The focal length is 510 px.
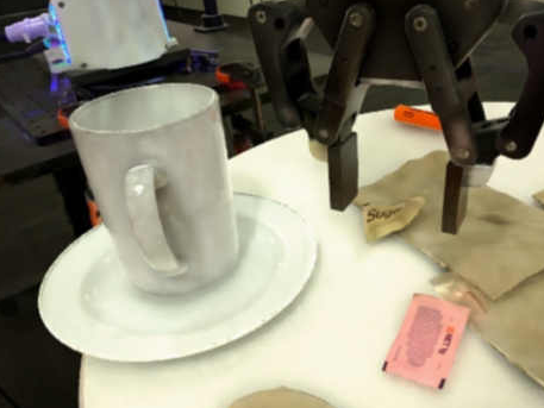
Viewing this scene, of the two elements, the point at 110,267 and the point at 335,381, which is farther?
the point at 110,267

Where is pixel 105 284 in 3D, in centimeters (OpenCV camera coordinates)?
(-11.8, 5.8, 37.4)

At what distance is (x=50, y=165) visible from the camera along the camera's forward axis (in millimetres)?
567

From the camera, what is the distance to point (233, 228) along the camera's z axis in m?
0.357

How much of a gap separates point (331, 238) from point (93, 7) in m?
0.482

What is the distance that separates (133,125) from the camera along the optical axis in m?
0.365

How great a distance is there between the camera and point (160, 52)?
73.5cm

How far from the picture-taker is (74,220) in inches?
60.50

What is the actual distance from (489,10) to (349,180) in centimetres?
10.8

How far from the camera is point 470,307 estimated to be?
0.302 meters

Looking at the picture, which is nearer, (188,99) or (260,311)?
(260,311)

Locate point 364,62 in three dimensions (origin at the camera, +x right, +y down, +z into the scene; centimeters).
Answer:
(4.0, -6.1, 21.7)

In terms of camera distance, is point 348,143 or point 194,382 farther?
point 194,382

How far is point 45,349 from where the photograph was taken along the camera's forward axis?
1.408m

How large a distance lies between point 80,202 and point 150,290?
1276 mm

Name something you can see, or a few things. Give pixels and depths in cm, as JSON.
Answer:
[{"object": "white cup", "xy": [147, 169], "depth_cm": 27.2}, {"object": "white plate", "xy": [273, 256], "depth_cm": 37.7}, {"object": "brown sugar packet", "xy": [388, 220], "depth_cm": 38.5}, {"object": "pink packet", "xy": [439, 326], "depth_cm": 29.0}]

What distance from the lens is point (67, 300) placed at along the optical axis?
13.71 inches

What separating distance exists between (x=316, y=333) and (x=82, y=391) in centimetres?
13.5
